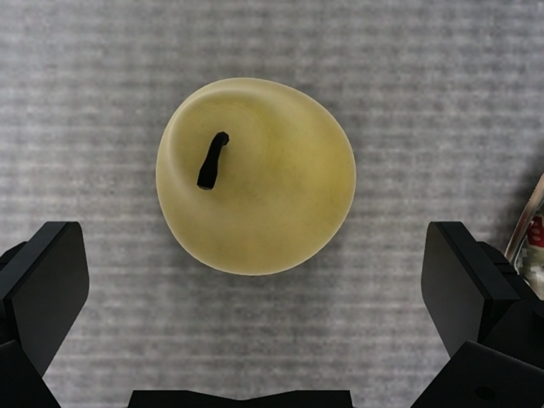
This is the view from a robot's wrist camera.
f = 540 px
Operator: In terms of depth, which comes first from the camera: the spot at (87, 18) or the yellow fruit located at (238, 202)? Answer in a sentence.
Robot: Looking at the spot at (87, 18) and the yellow fruit located at (238, 202), what sits nearer the lens is the yellow fruit located at (238, 202).
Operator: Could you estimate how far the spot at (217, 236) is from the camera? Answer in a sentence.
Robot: In this image, the depth of the spot at (217, 236) is roughly 0.180 meters.
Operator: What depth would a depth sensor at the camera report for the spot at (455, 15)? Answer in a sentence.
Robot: Seen from the camera, the spot at (455, 15) lies at a depth of 0.237 meters.
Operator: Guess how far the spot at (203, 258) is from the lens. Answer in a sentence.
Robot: The camera sees the spot at (203, 258) at a depth of 0.198 meters.
